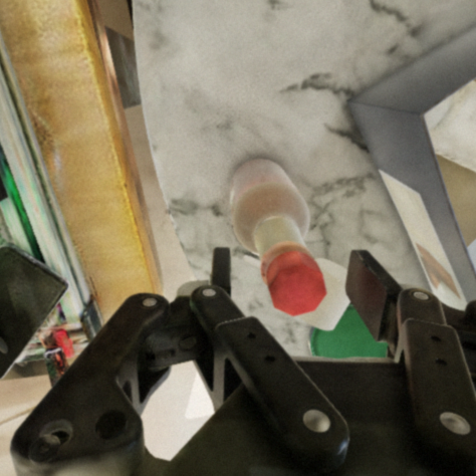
The gripper-frame move from the fingertips to the red cap sauce bottle near <268, 226> is zero centimetres left, one centimetre up and four centimetres forward.
With respect to the gripper tips, the lateral displacement of the phone is twenty-three centimetres left.
Lining the jaws up with the surface at <451, 4> requires a translation of fourteen centimetres right and thirteen centimetres up.
Measured left/right from the fingertips, the surface at <453, 227> sits ten centimetres right.
Aiming the tool tip at the surface at <201, 272> without moving forward requires five centimetres left and nine centimetres down.
